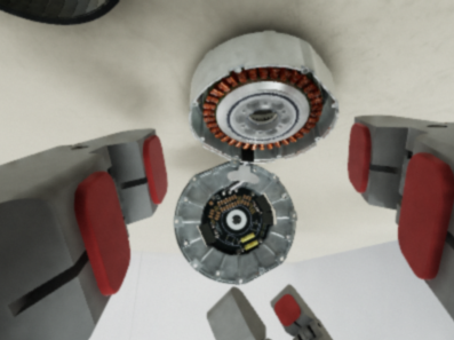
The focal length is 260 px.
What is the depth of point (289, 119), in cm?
17.0
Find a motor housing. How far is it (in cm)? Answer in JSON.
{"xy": [256, 60], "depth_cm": 12.5}
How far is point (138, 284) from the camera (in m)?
0.607
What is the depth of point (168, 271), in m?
0.658
